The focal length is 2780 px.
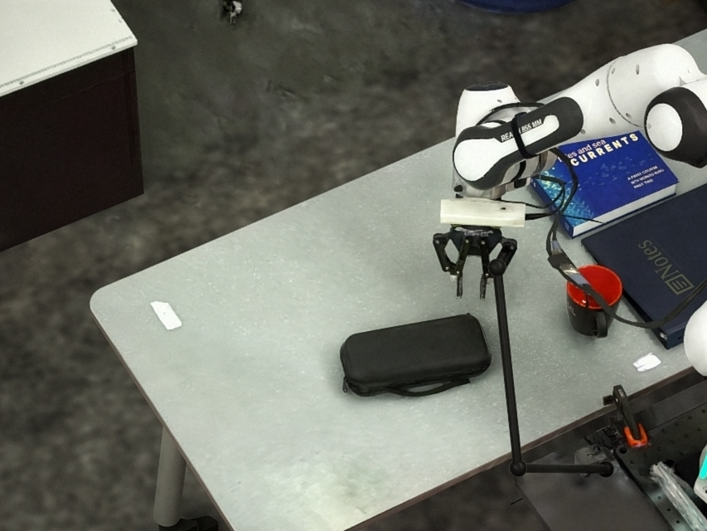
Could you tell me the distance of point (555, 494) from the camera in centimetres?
429.8

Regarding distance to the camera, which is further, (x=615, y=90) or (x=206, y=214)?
(x=206, y=214)

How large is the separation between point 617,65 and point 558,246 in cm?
32.1

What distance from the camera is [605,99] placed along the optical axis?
4.100m

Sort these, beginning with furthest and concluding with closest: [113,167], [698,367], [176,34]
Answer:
[176,34]
[113,167]
[698,367]

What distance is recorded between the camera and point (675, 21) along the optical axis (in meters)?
6.000

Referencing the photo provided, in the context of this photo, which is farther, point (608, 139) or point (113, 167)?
point (113, 167)

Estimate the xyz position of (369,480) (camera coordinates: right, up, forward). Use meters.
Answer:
(0.024, -0.335, 4.319)

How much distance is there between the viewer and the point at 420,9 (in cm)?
601.5

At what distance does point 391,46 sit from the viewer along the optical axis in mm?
5944

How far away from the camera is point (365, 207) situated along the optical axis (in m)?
4.669

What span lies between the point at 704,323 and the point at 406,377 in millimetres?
605

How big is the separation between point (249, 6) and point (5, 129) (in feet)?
2.872

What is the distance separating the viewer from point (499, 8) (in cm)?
598.9

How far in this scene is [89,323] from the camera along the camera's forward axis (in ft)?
17.929

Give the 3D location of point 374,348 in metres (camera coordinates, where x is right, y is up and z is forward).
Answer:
(0.033, -0.131, 4.411)

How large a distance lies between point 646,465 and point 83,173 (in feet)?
5.406
